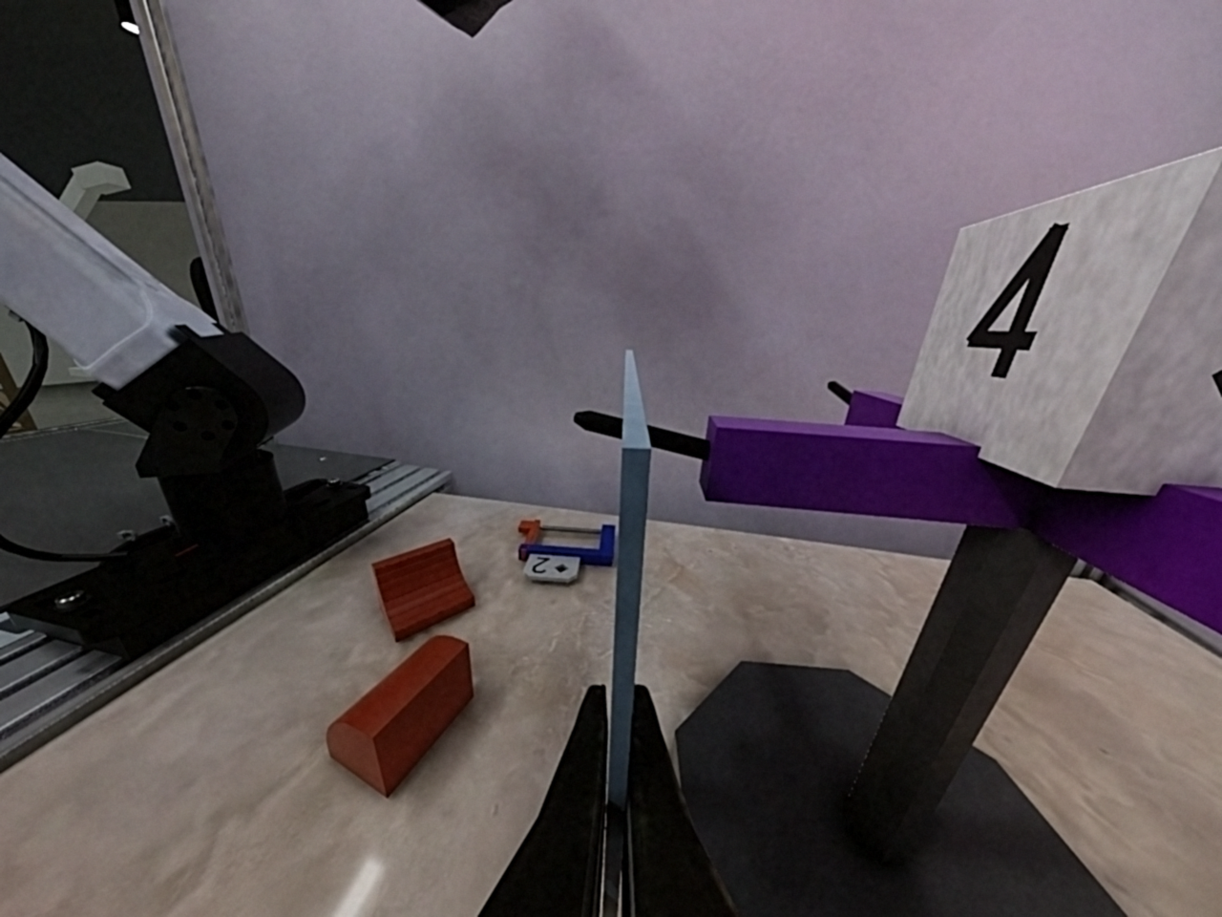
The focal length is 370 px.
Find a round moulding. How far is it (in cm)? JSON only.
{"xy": [365, 739], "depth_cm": 15.5}
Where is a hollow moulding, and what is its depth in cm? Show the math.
Pixel: (433, 578)
Endpoints: (407, 551), (435, 624)
Span in pixels = √((435 − 407)² + (624 − 551)²) = 78 px
Physical span ≈ 5.6 cm
Depth = focal length × physical span / span in pixels = 370 × 5.6 / 78 = 26.6 cm
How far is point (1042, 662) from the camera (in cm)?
25.8
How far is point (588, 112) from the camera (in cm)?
35.4
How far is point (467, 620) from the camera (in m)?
0.27
